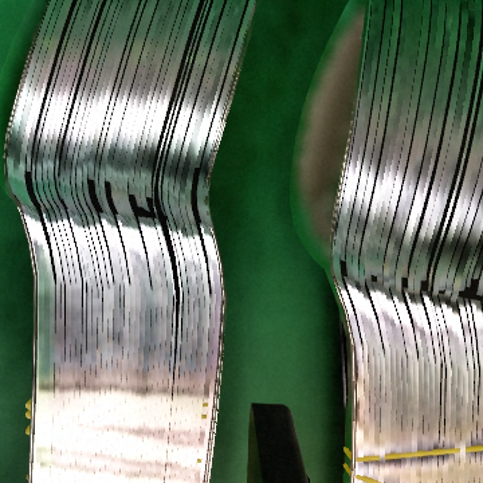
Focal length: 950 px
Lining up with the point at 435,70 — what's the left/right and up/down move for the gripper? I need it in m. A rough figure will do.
0.06 metres right and 0.06 metres up, roughly.
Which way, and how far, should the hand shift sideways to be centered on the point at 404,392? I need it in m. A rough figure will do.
Close to 0.06 metres right.
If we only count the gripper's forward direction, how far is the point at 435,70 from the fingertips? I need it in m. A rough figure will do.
About 0.04 metres along the axis.
